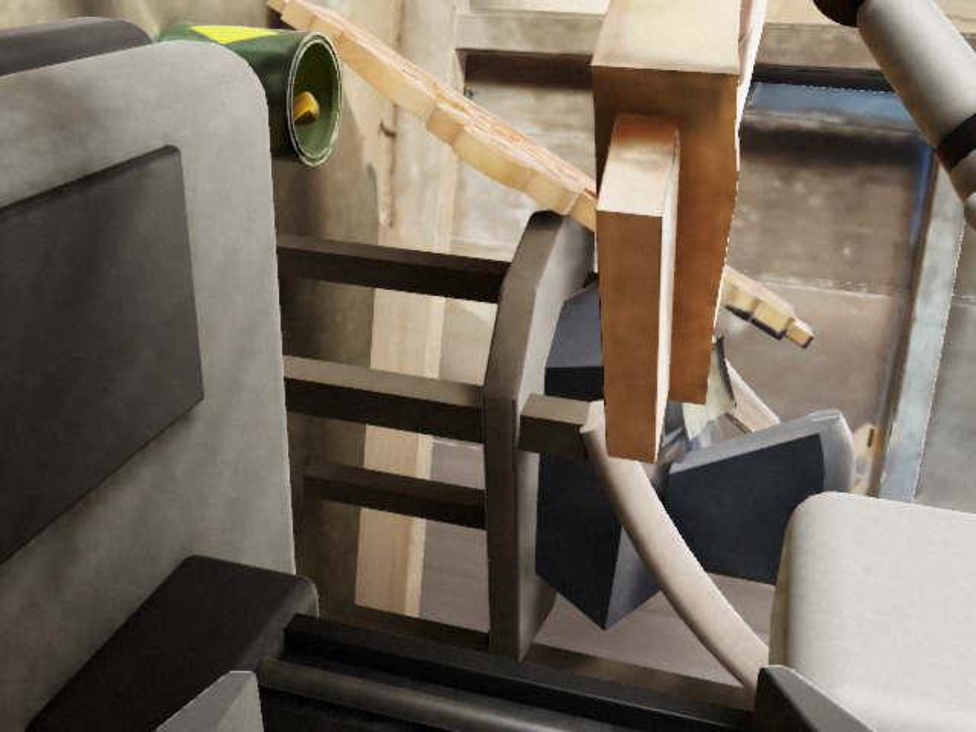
The carved wooden panel at column 685, row 110 or pixel column 116, row 389: which one is nearer the fingertips? Answer in JSON.
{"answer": "carved wooden panel at column 685, row 110"}
quick one: wrist camera frame, up or down for the fingers to point at pixel column 627, row 229
Answer in JSON.
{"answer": "up"}
move needed by the fingertips to reach pixel column 752, row 12, gripper frame
Measure in millimeters. Answer in JSON. Count right and down and forward as positive.
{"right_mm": 64, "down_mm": -59, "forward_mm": 181}
how far do I still have to push forward to be even with pixel column 627, row 229
Measure in millimeters. Answer in JSON.
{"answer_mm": 93}
Which way is pixel column 627, row 229 from the fingertips, left or right, and how far? Measure in millimeters. Answer in JSON. Positive means right.
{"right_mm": 23}
